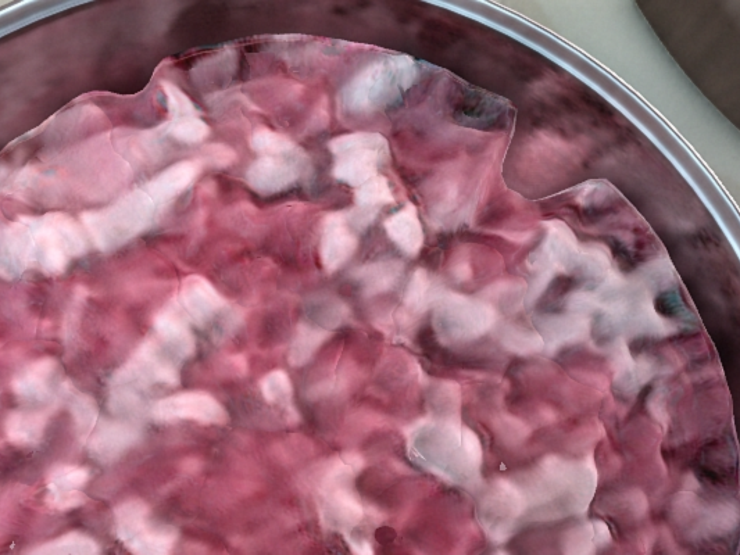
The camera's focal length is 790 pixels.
Give me the range from the camera to the point at (x=272, y=552). Answer in m. No need to be exact. About 0.19 m
From this vantage point, how far off is the point at (x=228, y=407)? Answer in m. No need to be exact. About 0.19 m
How far are the point at (x=228, y=407) and the point at (x=428, y=42) from each other? Answer in m. No need to be exact. About 0.10 m
how far between the point at (x=293, y=95) and the point at (x=247, y=29)
Answer in m. No need to be exact. About 0.02 m
In this image, is the point at (x=662, y=419) over 0.1 m away from the camera? Write 1 for yes and 0 for no. 1
In this picture, how far from the camera is the point at (x=293, y=95)? Answer in m. No need to be exact. About 0.21 m
How far apart, point to point, are the point at (x=590, y=490) and the point at (x=662, y=419)? Answer in m. No need to be exact. About 0.03 m
What depth does the camera see the point at (x=590, y=490) at? Answer in m. No need to be exact. About 0.19 m
